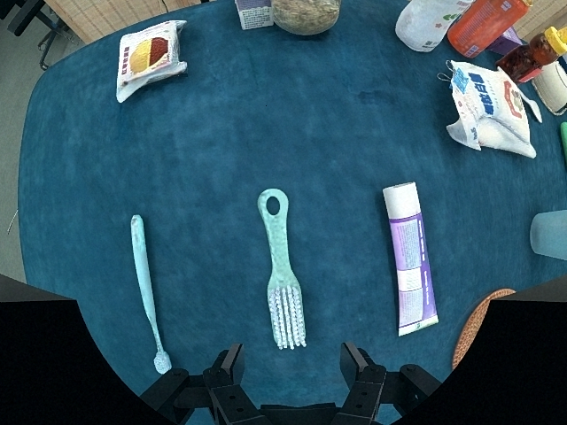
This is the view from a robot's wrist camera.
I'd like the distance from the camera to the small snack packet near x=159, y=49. around 21.9 cm
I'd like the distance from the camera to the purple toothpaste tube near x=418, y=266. around 21.6 cm
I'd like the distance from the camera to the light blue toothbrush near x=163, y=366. around 22.3 cm
